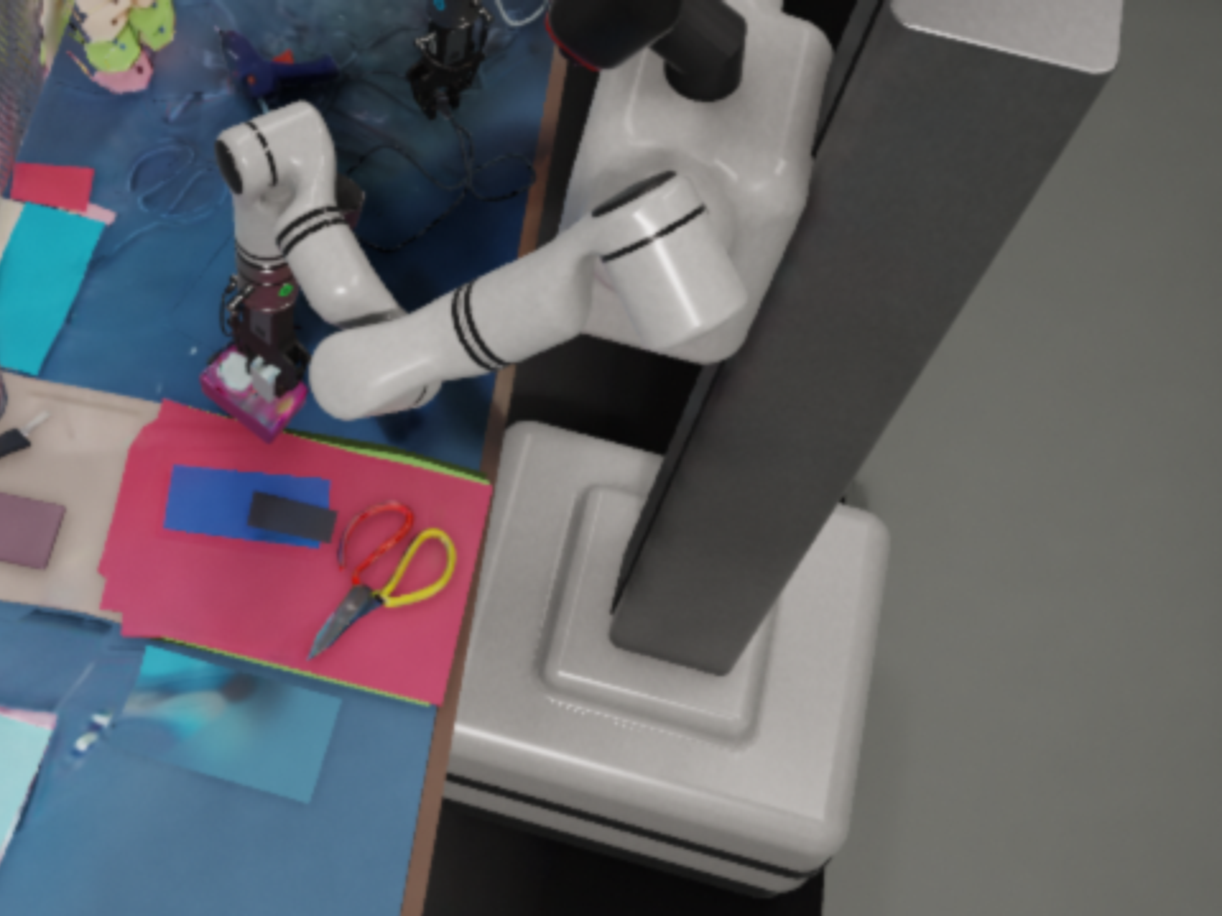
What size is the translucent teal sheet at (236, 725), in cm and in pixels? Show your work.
True size ≈ 19.4 cm
Opposite edges: (130, 695), (326, 751)
Apparent size = √((326 - 130)² + (751 - 695)²) = 204 px
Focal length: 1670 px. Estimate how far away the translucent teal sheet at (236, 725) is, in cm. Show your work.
Distance from the camera = focal length · true size / apparent size = 1670 · 19.4 / 204 = 158.8 cm
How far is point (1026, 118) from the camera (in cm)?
117.5
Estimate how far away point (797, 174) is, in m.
1.298
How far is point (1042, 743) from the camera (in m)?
2.438
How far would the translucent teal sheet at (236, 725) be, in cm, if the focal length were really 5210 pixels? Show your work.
Distance from the camera = focal length · true size / apparent size = 5210 · 19.4 / 204 = 495.5 cm
